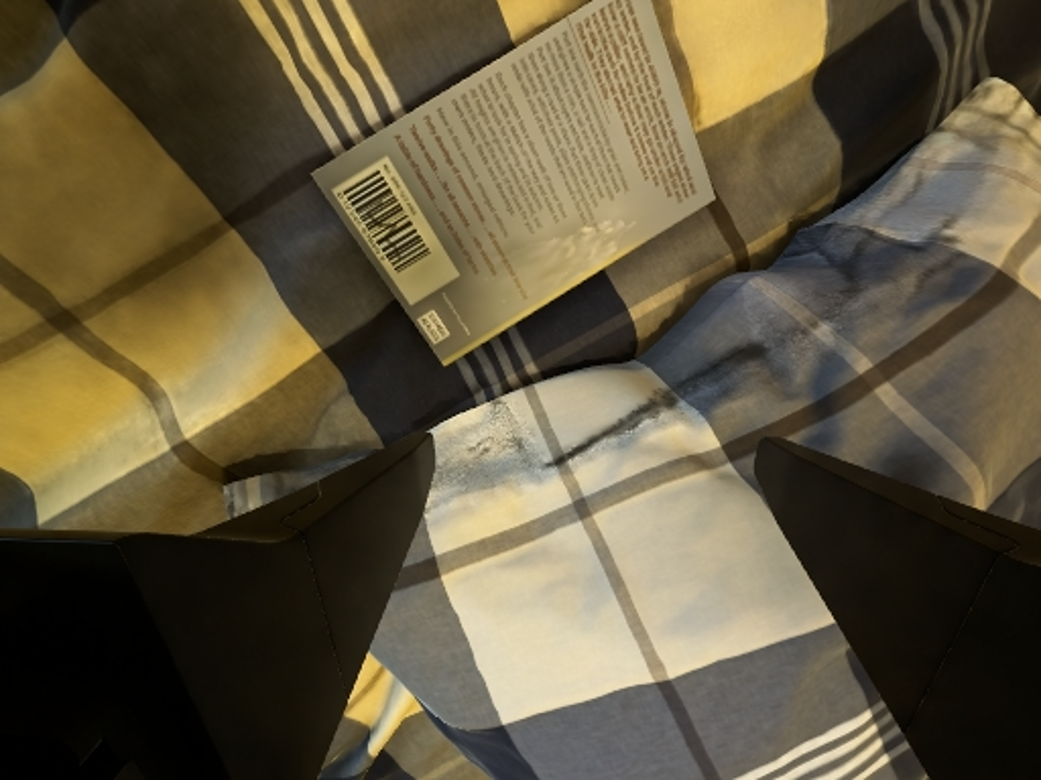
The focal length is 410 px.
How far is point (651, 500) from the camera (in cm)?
18.9
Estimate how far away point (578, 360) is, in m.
0.237
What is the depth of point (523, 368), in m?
0.235
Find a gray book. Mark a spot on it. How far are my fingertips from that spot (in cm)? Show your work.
Where the fingertips would meet: pixel (591, 454), depth ≈ 10.8 cm
Gray book: pixel (464, 169), depth ≈ 19.2 cm
Forward = object depth - fingertip depth = 19.2 - 10.8 = 8.4 cm
Right of the fingertips ≈ -4.5 cm
Down from the fingertips ≈ -12.0 cm
Distance = sqrt(forward^2 + right^2 + down^2) = sqrt(8.4^2 + (-4.5)^2 + (-12.0)^2) = 15.3 cm
